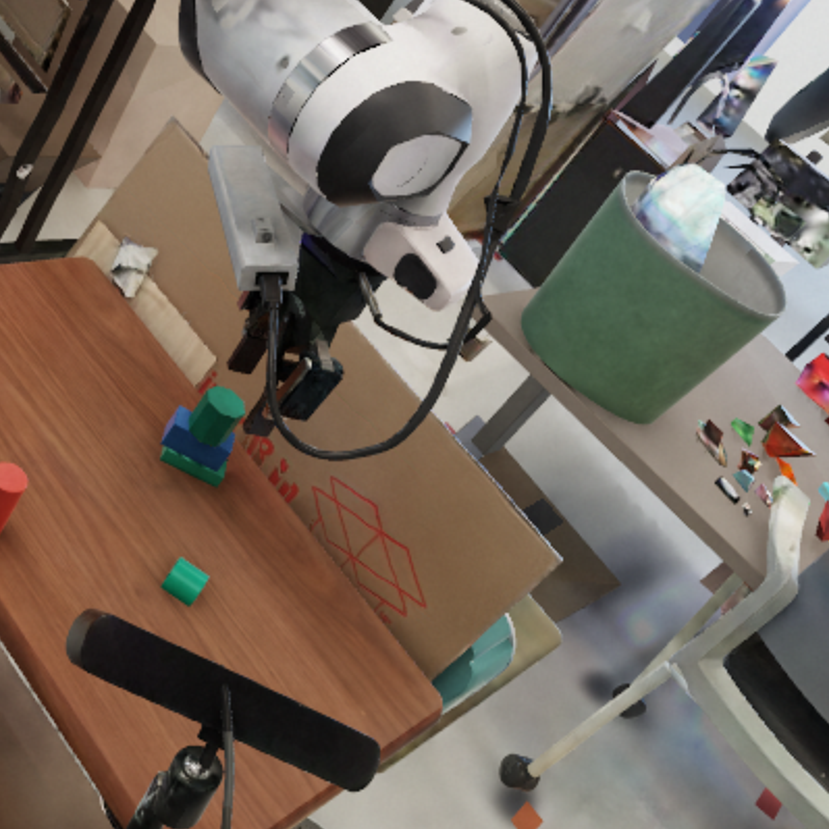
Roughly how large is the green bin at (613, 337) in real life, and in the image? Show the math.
Real size ~ 42.6 cm
Edges: (553, 371), (729, 224)
Apparent size = sqrt((729 - 553)**2 + (371 - 224)**2) = 229 px
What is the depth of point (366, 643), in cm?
102.9
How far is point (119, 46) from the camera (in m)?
2.055
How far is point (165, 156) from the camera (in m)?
1.199
